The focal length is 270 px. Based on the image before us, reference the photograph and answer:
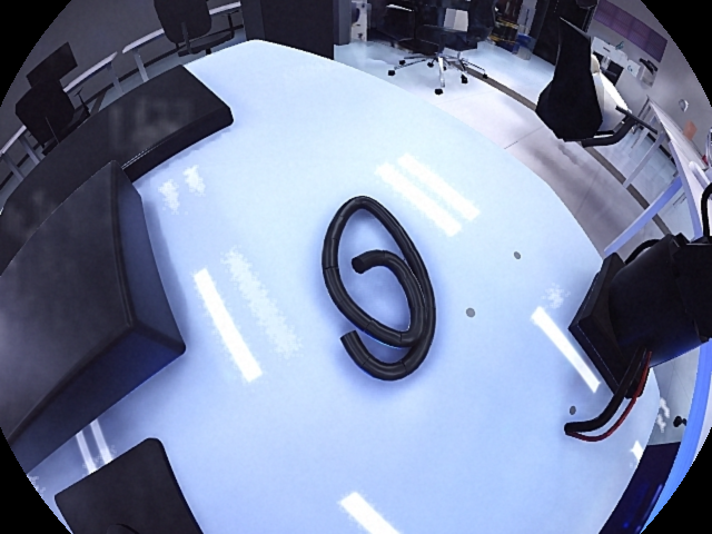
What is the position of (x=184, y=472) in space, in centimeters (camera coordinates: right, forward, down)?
(-8.0, 8.1, 9.5)

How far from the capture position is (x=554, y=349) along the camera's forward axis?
114mm

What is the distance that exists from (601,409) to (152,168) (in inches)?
14.56

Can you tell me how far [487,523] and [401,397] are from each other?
81 mm

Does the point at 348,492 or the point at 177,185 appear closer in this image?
the point at 348,492

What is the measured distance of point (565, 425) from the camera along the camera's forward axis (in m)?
0.092

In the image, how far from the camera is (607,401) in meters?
0.096

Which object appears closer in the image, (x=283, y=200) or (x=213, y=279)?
(x=213, y=279)

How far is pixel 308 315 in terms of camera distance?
123mm

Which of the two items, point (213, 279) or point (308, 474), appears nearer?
point (308, 474)

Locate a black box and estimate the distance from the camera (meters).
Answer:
(71, 279), 0.077 meters

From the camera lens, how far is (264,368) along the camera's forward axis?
109 millimetres

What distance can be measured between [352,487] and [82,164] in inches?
14.16

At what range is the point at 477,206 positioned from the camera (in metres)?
0.160

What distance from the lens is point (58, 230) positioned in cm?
9.1

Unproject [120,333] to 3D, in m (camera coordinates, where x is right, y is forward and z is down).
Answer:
(-0.086, 0.070, 0.024)

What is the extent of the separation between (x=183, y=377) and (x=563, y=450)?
196mm

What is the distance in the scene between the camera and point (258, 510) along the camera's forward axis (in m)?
0.077
